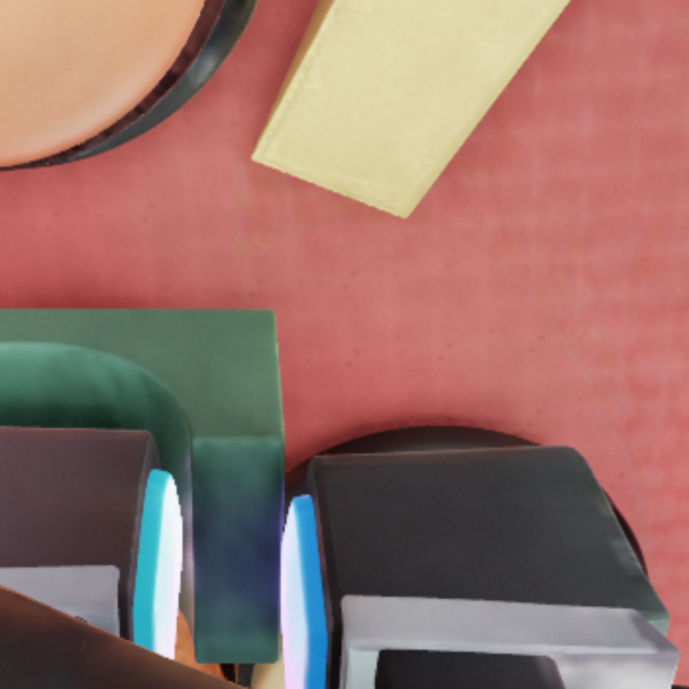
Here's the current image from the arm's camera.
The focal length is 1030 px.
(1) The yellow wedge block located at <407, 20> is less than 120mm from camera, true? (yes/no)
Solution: No.
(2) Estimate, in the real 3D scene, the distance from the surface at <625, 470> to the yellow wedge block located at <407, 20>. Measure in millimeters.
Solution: About 107mm.
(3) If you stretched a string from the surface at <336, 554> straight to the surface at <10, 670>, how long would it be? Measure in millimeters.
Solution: About 52mm.
